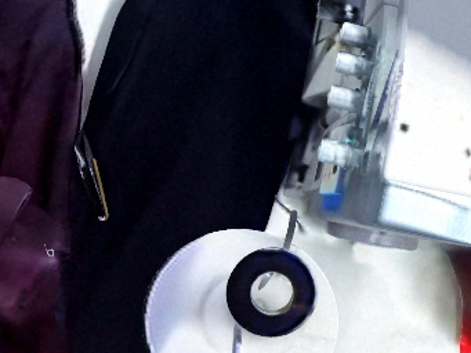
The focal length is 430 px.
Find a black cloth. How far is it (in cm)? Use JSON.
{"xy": [234, 24], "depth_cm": 52.1}
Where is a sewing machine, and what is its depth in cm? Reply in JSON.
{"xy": [392, 131], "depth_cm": 30.7}
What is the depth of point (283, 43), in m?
0.515
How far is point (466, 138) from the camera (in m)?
0.306
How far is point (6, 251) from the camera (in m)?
0.465
